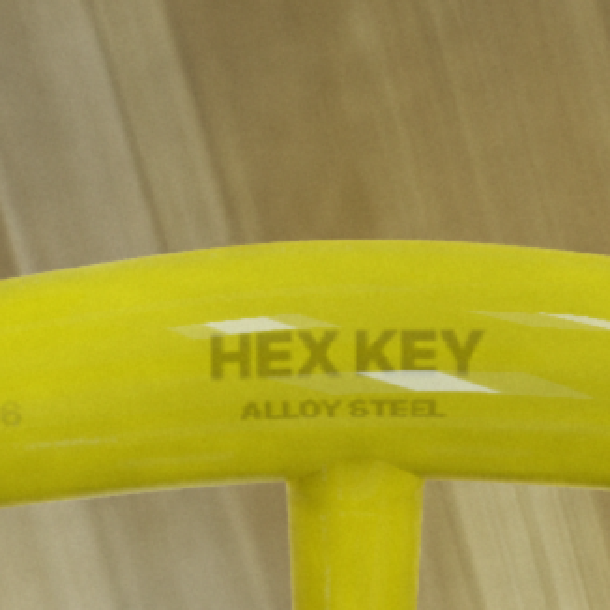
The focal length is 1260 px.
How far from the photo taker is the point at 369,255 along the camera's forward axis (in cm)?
9.2

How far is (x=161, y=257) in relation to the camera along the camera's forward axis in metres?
0.095

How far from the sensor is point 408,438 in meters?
0.091

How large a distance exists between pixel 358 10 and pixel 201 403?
0.545ft

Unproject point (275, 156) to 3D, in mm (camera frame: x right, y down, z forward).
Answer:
(-5, -28, 242)

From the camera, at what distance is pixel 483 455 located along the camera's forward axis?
3.64 inches

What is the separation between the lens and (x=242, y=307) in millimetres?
90

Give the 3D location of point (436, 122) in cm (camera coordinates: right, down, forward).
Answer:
(2.5, -3.5, 24.4)

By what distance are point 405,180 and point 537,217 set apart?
0.088ft

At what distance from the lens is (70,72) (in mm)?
239

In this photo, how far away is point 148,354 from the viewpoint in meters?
0.090

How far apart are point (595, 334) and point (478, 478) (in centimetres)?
1.4

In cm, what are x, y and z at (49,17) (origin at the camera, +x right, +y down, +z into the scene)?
(-4.8, -5.3, 23.9)

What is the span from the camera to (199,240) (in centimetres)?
24.0

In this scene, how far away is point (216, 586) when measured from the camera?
0.788 feet

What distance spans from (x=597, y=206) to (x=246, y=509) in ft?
0.295
